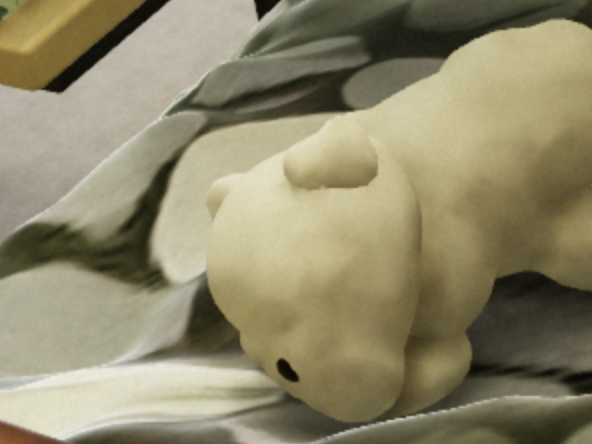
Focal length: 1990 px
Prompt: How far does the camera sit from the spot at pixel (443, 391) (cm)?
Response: 62.0 centimetres

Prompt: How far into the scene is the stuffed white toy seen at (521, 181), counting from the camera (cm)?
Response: 61.7 centimetres

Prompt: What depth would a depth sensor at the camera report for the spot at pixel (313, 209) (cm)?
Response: 57.5 centimetres

